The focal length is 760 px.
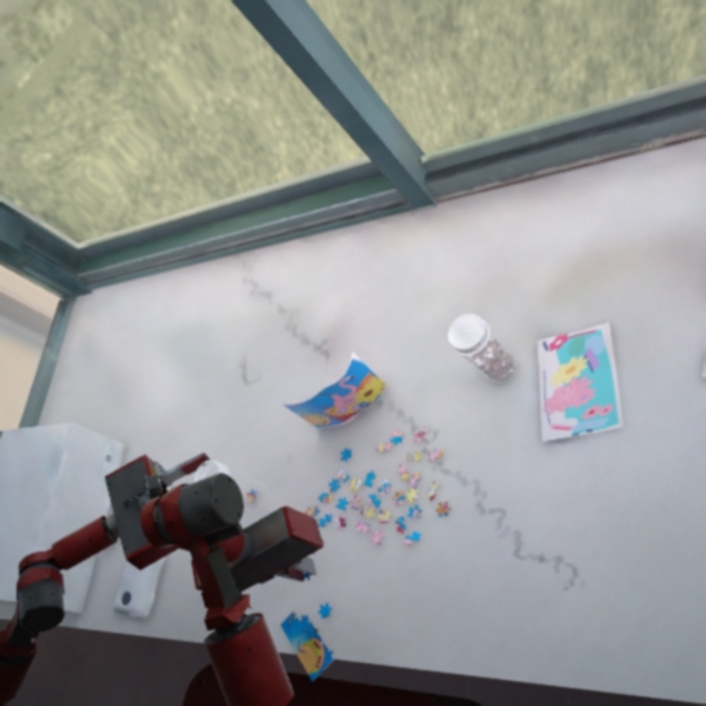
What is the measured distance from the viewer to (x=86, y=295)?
180.2 centimetres

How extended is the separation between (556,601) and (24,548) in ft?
3.014

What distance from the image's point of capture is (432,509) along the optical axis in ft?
3.523

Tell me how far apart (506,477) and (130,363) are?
35.32 inches

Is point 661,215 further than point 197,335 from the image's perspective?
No

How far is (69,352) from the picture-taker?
5.713 feet

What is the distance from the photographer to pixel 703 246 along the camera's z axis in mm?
1014

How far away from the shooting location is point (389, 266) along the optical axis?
51.50 inches

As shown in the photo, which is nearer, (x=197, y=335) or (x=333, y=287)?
(x=333, y=287)

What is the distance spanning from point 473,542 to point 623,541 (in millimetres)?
197

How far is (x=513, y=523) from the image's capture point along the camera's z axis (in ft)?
3.282

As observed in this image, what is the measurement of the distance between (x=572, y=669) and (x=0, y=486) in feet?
3.575

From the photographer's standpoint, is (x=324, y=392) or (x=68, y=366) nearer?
(x=324, y=392)

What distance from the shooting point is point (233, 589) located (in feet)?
2.806

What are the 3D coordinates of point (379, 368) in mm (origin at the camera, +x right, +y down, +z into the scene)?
(44, 26, 1228)

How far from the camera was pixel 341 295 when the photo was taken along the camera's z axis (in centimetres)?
134.3

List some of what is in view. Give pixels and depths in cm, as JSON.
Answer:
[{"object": "curled picture sheet", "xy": [355, 392], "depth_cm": 116.3}, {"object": "clear jar", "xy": [490, 364], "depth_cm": 104.4}, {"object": "colourful picture card", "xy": [581, 359], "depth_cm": 104.2}]

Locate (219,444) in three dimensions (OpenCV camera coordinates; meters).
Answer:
(-0.238, 0.164, 1.356)
